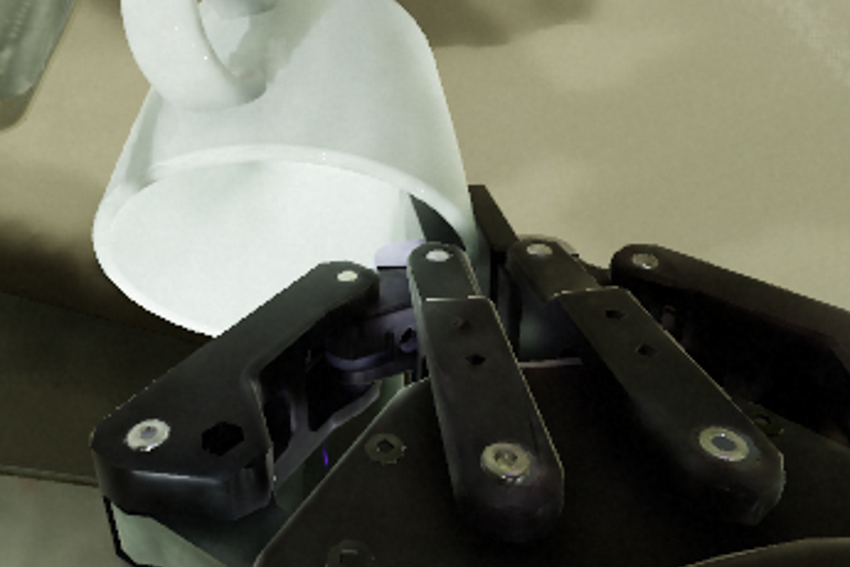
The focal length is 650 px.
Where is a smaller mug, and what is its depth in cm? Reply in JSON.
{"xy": [301, 99], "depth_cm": 12.7}
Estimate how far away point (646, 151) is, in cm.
29.1
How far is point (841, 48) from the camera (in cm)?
24.1
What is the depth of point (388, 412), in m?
0.092
